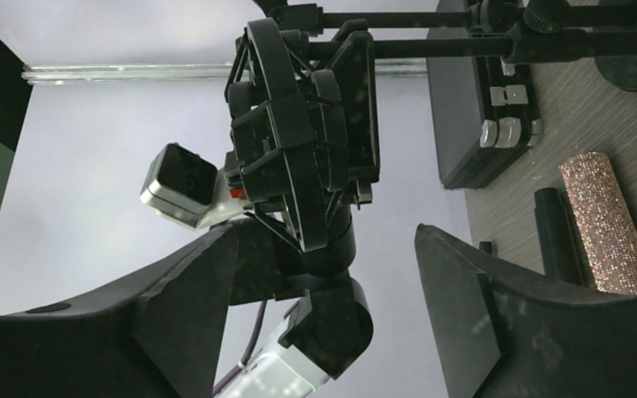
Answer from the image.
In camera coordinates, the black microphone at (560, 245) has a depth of 415 mm.
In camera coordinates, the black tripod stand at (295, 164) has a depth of 134 mm.
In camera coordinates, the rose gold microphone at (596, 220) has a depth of 341 mm.
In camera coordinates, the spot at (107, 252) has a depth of 817 mm.
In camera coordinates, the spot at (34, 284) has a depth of 795 mm.
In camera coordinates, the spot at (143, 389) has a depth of 83 mm.
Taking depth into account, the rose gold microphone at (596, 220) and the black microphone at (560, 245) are 81 mm apart.
